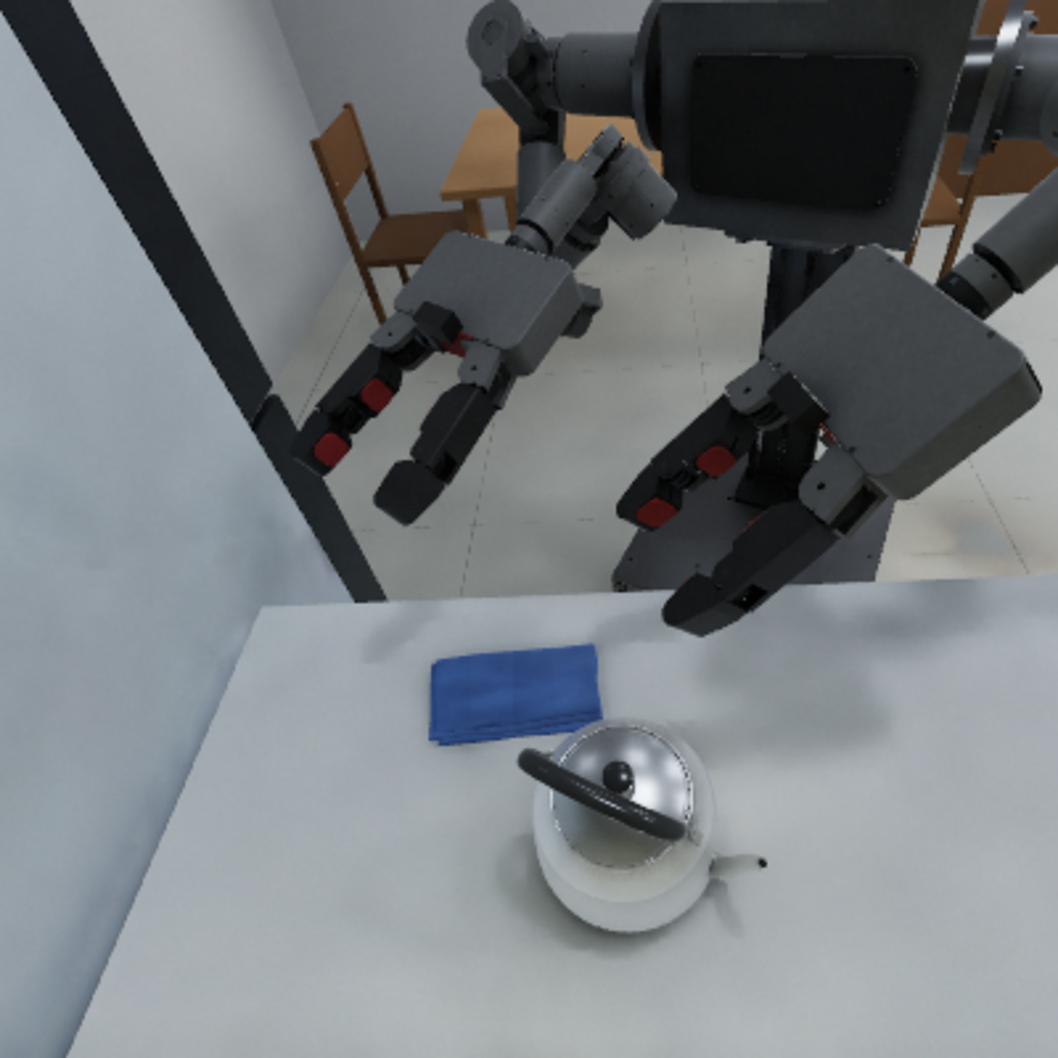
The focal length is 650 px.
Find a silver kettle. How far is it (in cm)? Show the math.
Position in the image: (633, 884)
Edge pixels: (541, 864), (708, 776)
Span in pixels = sqrt((708 - 541)^2 + (864 - 776)^2) = 189 px
Real span: about 15.0 cm
Depth = focal length * real span / span in pixels = 650 * 15.0 / 189 = 51.6 cm
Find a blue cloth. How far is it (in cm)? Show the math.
Position in the image: (464, 707)
Edge pixels: (431, 703), (597, 686)
Span in pixels = sqrt((597 - 431)^2 + (703 - 686)^2) = 167 px
Real span: about 17.4 cm
Depth = focal length * real span / span in pixels = 650 * 17.4 / 167 = 67.7 cm
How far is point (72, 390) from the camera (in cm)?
57.0
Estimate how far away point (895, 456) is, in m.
0.424
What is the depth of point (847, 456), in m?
0.451
